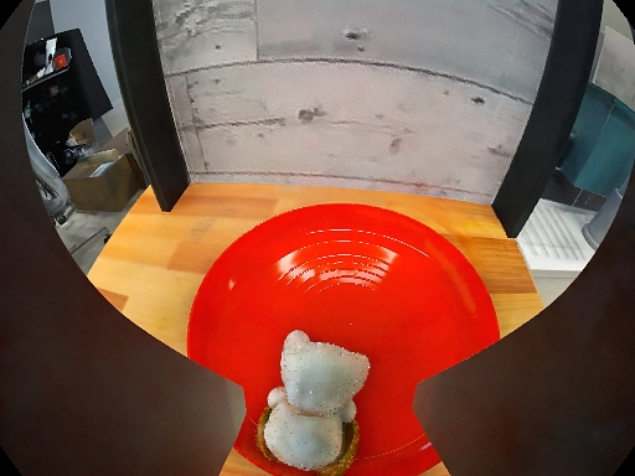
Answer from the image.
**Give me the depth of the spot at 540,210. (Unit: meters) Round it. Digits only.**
0.24

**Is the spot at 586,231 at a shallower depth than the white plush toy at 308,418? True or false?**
False.

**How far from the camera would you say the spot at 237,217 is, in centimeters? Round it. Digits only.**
22

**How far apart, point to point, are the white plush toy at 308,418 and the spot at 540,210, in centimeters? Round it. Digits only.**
33

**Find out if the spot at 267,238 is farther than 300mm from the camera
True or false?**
False.

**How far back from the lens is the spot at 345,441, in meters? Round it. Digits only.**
0.09

